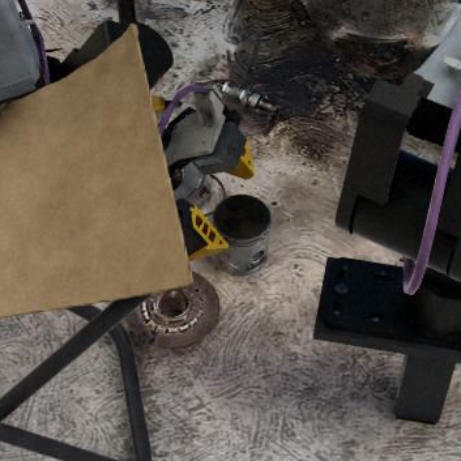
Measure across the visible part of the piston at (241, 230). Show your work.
Physical span ≈ 8.2 cm
Edge pixels: (240, 276), (242, 194)
Apparent span = √((242 - 240)² + (276 - 194)²) = 82 px
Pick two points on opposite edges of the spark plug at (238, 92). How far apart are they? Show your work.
Physical span ≈ 7.8 cm
Edge pixels: (215, 80), (276, 113)
Apparent span = √((276 - 215)² + (113 - 80)²) = 69 px
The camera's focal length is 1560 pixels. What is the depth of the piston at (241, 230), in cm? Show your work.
Distance from the camera = focal length · physical span / apparent span = 1560 · 8.2 / 82 = 156.0 cm
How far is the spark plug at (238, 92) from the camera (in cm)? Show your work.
Distance from the camera = focal length · physical span / apparent span = 1560 · 7.8 / 69 = 176.3 cm
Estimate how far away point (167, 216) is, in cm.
118.7
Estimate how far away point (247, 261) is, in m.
1.534
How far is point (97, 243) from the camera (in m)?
1.229
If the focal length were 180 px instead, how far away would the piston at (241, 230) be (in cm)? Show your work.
Distance from the camera = focal length · physical span / apparent span = 180 · 8.2 / 82 = 18.0 cm
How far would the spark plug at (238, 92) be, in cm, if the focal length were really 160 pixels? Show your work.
Distance from the camera = focal length · physical span / apparent span = 160 · 7.8 / 69 = 18.1 cm
